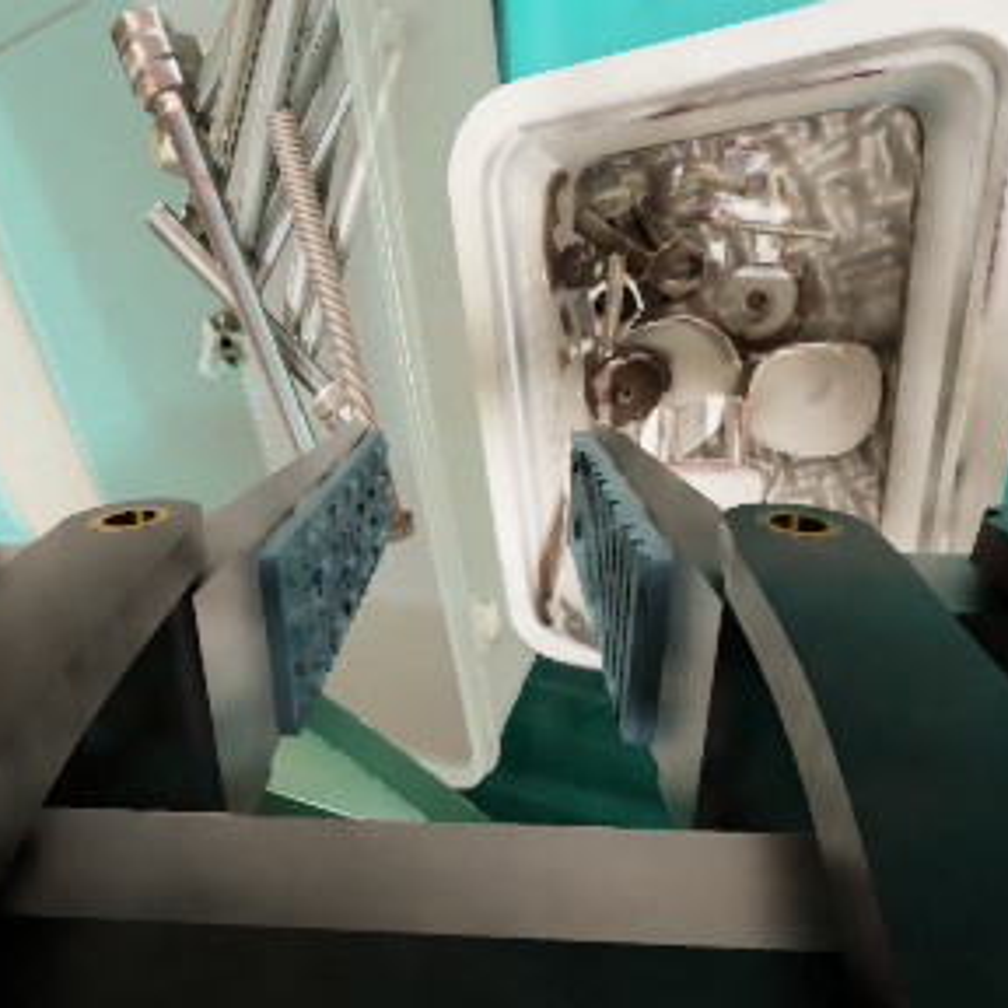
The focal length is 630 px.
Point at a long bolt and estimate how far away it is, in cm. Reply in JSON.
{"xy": [159, 68], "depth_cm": 19.5}
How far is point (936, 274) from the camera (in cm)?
13.7
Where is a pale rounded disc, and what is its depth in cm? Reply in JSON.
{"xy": [817, 407], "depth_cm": 16.2}
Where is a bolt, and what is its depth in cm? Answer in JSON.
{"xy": [250, 33], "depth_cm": 18.1}
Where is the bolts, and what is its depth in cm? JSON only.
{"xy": [253, 218], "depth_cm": 20.9}
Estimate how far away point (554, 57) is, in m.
0.18
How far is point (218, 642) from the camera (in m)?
0.05
